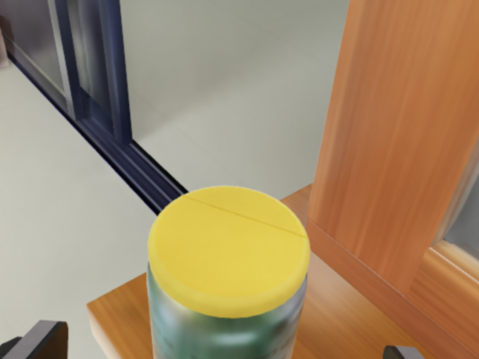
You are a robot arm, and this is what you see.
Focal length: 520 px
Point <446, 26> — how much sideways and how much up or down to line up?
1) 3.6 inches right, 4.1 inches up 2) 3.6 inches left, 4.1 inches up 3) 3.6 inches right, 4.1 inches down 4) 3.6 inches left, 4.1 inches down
1
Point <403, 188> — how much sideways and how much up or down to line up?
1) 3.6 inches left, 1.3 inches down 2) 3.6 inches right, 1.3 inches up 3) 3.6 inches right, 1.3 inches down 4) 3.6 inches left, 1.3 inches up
2
